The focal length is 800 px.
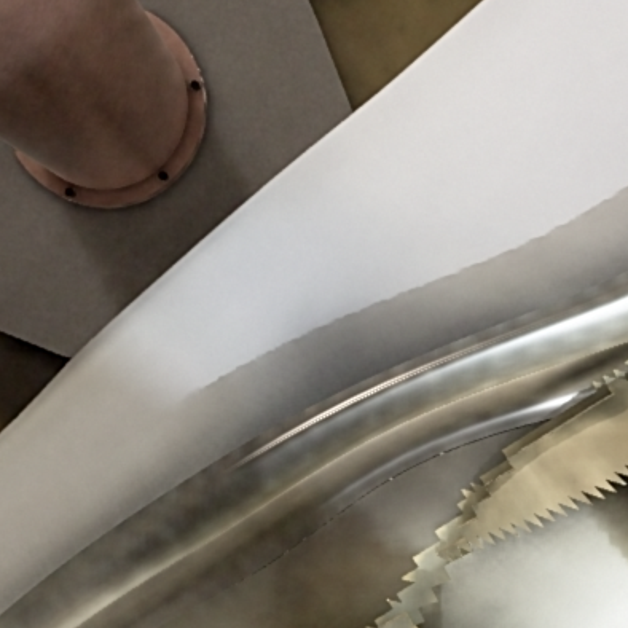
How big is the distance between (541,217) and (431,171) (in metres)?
0.027

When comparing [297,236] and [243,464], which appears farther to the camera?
[297,236]

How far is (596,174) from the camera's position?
181 mm

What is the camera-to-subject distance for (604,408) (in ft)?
0.554

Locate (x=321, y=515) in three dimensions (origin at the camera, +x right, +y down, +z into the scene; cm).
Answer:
(0.2, 4.6, 17.8)

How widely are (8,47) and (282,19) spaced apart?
0.395 m

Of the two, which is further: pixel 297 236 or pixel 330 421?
pixel 297 236

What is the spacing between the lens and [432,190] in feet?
0.604

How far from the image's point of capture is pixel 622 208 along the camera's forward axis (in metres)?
0.180

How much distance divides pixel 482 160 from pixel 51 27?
0.468 m

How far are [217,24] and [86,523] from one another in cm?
79.1

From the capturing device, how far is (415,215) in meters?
0.184

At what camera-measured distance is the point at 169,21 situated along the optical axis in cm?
89.8

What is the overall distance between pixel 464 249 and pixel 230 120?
73.6cm

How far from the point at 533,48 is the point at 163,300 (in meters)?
0.101

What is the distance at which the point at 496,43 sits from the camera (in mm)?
186

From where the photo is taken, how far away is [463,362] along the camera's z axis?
15.5cm

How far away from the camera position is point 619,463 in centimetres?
15.4

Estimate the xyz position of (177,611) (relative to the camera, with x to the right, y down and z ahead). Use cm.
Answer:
(-3.1, 6.8, 17.9)

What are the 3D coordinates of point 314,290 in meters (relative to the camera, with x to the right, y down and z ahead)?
(0.001, -0.005, 0.185)
